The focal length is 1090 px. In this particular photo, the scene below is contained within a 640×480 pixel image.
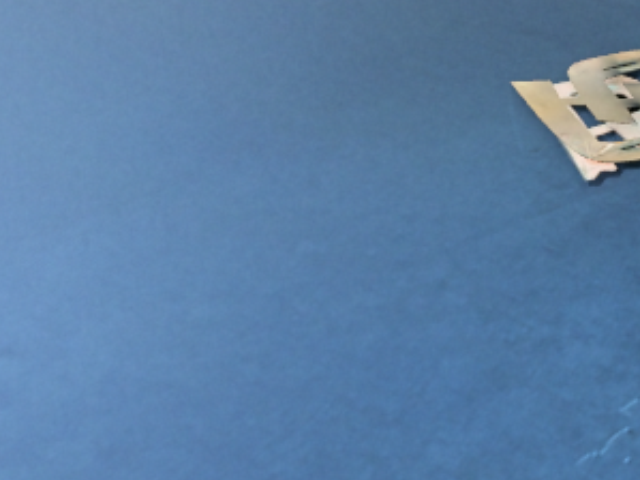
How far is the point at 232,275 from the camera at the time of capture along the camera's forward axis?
0.564 metres

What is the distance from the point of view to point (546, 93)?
699 millimetres

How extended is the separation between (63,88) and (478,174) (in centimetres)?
25.5

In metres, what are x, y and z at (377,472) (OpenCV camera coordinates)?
(0.025, 0.099, 0.465)

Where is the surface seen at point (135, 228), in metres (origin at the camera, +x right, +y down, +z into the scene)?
(-0.093, -0.005, 0.592)

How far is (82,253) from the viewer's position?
1.890 feet

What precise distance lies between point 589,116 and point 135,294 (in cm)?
31.1

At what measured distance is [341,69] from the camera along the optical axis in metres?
0.722

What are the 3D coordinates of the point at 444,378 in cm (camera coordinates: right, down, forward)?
(5.8, 6.5, 50.7)

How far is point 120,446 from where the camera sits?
478 mm

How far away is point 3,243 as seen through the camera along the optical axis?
0.582m

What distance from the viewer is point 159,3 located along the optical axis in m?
0.783

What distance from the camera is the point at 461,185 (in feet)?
2.055

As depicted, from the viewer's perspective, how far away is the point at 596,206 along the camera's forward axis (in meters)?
0.612

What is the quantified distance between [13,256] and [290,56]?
242 millimetres

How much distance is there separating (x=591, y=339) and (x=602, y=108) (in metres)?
0.213
